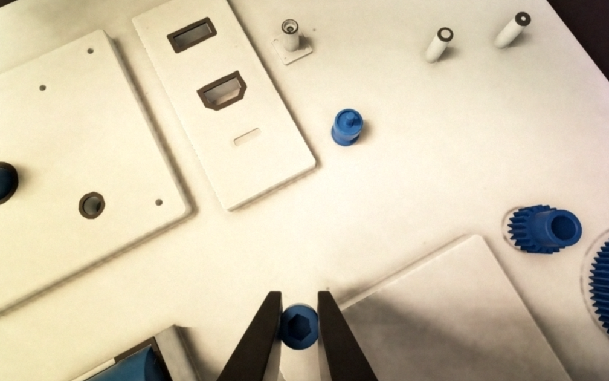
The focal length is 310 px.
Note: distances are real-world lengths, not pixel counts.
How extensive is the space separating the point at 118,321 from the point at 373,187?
138mm

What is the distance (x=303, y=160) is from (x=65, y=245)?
4.65 inches

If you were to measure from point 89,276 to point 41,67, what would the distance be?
110mm

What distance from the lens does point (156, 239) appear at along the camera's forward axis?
155mm

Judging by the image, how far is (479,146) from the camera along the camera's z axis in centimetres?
16.1

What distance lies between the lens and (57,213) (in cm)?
14.9

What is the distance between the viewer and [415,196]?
0.157 metres

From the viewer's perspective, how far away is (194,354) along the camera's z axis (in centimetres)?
14.6

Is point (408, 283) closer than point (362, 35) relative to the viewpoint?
Yes

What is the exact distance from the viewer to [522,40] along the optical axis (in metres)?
0.171

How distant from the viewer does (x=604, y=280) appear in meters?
0.142

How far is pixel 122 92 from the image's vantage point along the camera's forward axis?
0.159 metres

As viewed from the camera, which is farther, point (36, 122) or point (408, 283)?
point (36, 122)

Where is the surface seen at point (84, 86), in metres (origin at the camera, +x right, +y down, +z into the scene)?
(-0.112, -0.053, 0.160)

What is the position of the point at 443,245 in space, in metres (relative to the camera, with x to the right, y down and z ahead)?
(0.068, 0.027, 0.151)

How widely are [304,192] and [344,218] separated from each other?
0.079 feet
